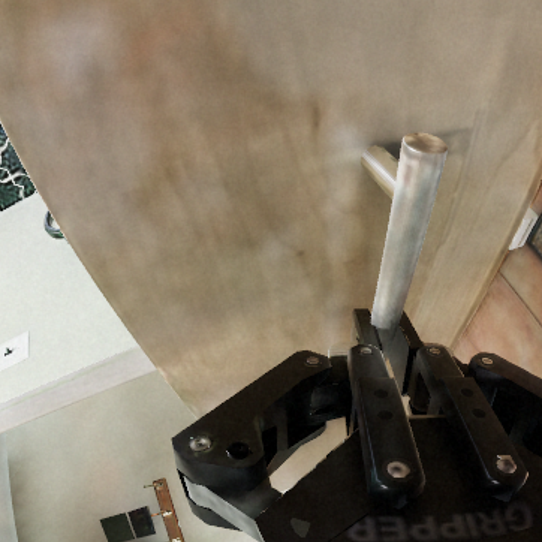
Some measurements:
Q1. Where along the depth axis is the spot at pixel (452, 139), counting from the camera, in inches?
A1. 4.7 in from the camera.

Q2. Where along the depth axis is the spot at pixel (223, 355), counting from the camera, in inches?
A2. 6.7 in from the camera.

Q3. Where along the depth axis is the spot at pixel (157, 207), counting from the camera, in inches?
A3. 4.1 in from the camera.

Q4. Where along the depth axis is the spot at pixel (47, 346), counting from the camera, in inches?
A4. 26.9 in from the camera.

Q5. Where along the depth axis is the spot at pixel (354, 538), counting from the camera, in inches?
A5. 2.3 in from the camera.

